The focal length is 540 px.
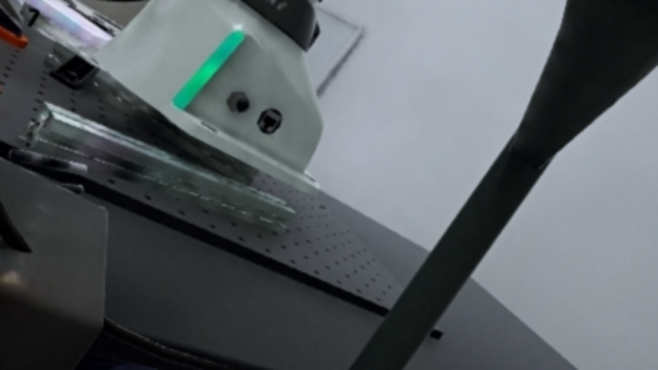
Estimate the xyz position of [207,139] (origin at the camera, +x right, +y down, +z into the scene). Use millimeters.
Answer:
(-89, -35, 421)

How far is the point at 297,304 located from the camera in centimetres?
39.7

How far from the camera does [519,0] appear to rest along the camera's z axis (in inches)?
57.84

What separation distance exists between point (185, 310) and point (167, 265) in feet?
0.144

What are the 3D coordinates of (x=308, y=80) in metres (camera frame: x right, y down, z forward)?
(-0.016, -0.095, 0.485)

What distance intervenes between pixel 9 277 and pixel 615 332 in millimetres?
1157

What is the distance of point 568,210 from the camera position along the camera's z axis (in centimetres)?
120.3

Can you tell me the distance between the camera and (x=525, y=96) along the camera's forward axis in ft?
4.473

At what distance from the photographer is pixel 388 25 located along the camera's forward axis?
69.68 inches

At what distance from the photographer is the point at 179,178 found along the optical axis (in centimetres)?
41.2

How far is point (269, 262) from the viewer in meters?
0.425

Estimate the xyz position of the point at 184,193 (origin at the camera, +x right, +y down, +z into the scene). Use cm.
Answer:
(-10.6, 0.5, 42.1)

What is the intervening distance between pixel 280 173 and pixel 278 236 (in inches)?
2.28

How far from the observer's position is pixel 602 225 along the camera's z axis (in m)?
1.145

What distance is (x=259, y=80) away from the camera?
17.63 inches

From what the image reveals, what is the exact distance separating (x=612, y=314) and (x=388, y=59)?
1.011 metres
